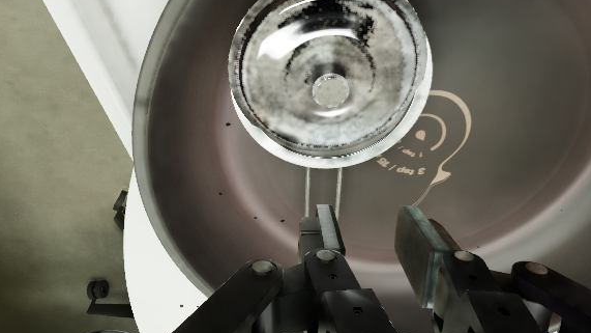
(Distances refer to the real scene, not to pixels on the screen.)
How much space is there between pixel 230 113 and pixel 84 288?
4.850ft

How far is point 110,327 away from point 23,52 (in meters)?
1.084

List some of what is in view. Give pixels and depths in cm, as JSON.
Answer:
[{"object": "office chair", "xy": [93, 288], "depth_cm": 139.6}, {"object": "round metal cookware", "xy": [354, 86], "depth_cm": 19.7}, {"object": "small round metal container", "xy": [351, 155], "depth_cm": 23.1}]

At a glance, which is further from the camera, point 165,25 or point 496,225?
point 496,225

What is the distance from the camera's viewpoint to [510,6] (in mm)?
208

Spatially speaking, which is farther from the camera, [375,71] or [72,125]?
[72,125]

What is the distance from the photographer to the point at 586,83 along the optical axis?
233mm

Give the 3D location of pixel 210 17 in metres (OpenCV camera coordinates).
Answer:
(-0.040, -0.070, 0.192)

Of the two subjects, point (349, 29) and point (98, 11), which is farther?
point (98, 11)

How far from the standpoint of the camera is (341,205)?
0.285 meters

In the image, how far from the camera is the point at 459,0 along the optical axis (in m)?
0.207

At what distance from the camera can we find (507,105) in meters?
0.241

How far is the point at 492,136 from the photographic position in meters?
0.253

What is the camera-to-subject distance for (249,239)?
0.950 feet

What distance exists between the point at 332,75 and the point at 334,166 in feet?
0.217

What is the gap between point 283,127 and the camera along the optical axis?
21.2cm

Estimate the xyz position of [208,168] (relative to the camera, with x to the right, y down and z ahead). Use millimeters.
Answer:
(-54, 1, 256)

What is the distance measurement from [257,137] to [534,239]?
21.7 centimetres
